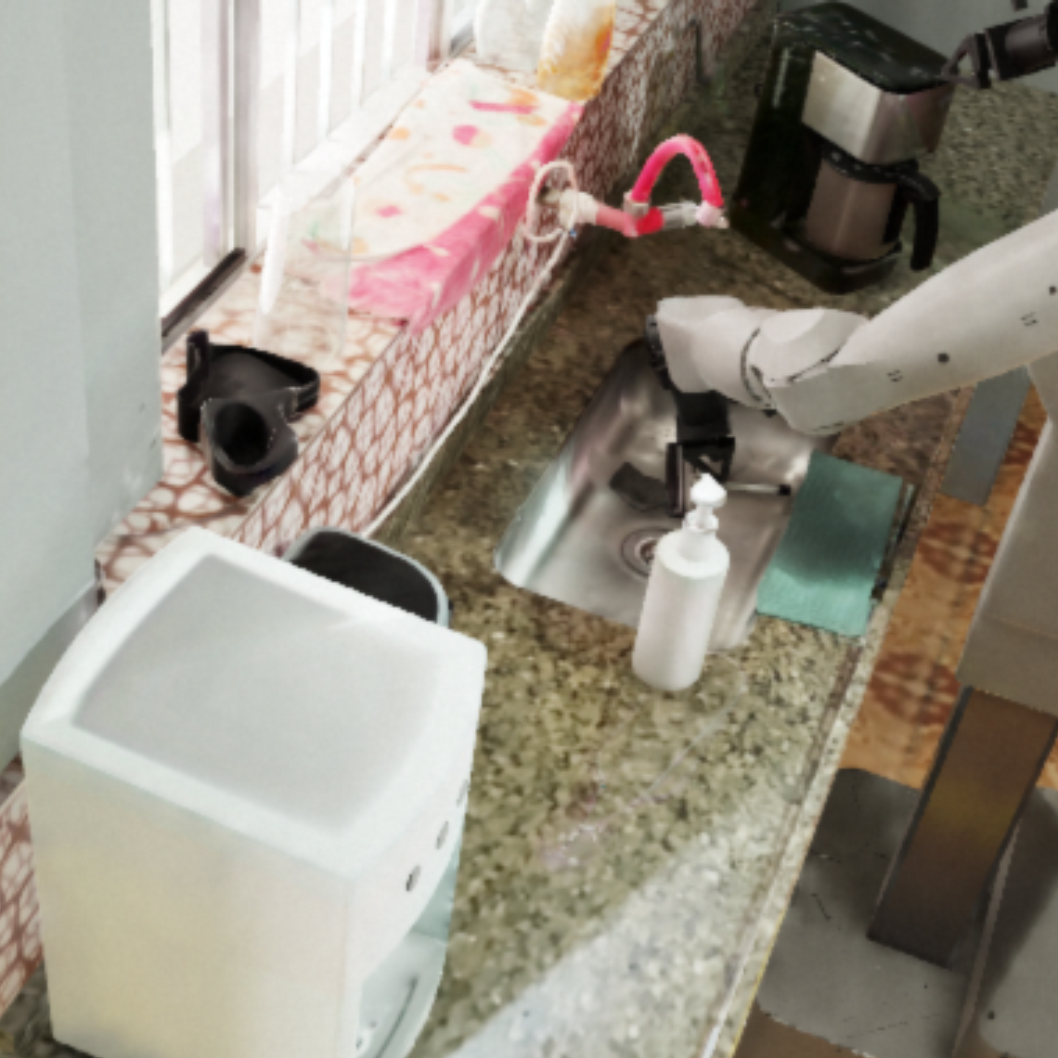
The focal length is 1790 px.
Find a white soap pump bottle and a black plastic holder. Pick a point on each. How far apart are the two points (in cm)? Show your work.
White soap pump bottle: at (691, 555), depth ≈ 177.8 cm
Black plastic holder: at (251, 413), depth ≈ 164.8 cm
Difference across the image ≈ 43.9 cm
Depth difference = 177.8 − 164.8 = 13.0 cm
Distance = √(difference across the image² + depth difference²) = √(43.9² + 13.0²) = 45.8 cm
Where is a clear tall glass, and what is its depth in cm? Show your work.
Position in the image: (299, 238)
Opposite edges: (264, 261), (350, 270)
Apparent span = √((350 − 264)² + (270 − 261)²) = 86 px
Physical span ≈ 8.2 cm
Depth = focal length × physical span / apparent span = 1790 × 8.2 / 86 = 170.7 cm
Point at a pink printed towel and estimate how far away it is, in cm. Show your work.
Position in the image: (474, 168)
Opposite edges: (370, 153), (512, 233)
Apparent span = √((512 − 370)² + (233 − 153)²) = 163 px
Physical span ≈ 18.5 cm
Depth = focal length × physical span / apparent span = 1790 × 18.5 / 163 = 203.2 cm
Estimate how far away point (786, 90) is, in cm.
242.6
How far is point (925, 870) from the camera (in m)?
2.374
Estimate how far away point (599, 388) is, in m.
2.282
